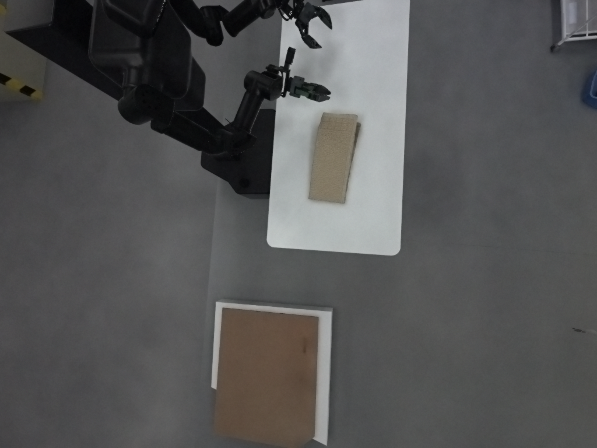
the long brown towel @ (330,129) distance from the white box @ (327,315) (m)	1.26
the white box @ (327,315) depth value (m)	1.76
3D distance between the brown board @ (274,402) and the spot at (213,326) (m)	0.74
